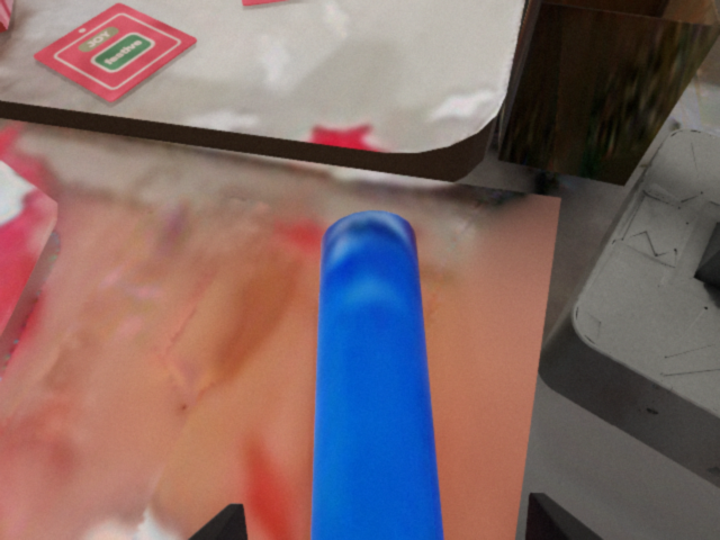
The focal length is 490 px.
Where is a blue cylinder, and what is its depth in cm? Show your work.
Pixel: (363, 313)
Edge pixels: (316, 375), (428, 375)
Apparent size = 428 − 316 = 112 px
True size ≈ 2.7 cm
Distance from the camera = focal length × true size / apparent size = 490 × 2.7 / 112 = 11.8 cm
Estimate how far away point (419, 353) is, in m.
0.116
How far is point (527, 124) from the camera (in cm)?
106.5
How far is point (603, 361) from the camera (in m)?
0.675
